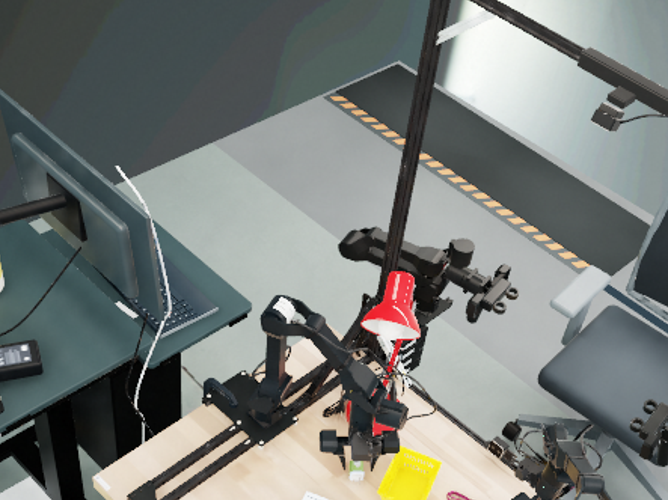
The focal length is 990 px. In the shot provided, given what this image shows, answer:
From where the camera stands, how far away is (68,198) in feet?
7.074

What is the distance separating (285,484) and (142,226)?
0.721 metres

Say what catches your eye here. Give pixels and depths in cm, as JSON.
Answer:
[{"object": "yellow bin", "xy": [400, 479], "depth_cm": 235.8}, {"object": "red desk lamp", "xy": [395, 300], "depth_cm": 214.7}]

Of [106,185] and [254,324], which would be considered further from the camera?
[254,324]

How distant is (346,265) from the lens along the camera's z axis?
408.6 centimetres

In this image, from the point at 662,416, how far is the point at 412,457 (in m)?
0.614

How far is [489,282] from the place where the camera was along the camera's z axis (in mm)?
2617

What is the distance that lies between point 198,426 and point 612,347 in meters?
1.474

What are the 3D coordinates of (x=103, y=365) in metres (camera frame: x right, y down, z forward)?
(-0.540, 0.272, 2.354)

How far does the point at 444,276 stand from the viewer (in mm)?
2652

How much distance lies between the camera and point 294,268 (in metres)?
4.041

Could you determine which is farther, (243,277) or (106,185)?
(243,277)

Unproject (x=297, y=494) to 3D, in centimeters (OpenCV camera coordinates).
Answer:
(-8.5, 57.4, 230.2)

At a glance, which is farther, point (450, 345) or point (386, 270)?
point (450, 345)

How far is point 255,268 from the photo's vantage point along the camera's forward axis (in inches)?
158.21

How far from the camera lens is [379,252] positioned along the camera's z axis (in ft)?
8.992

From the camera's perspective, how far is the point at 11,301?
2475 mm

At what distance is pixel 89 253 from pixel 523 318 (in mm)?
2170
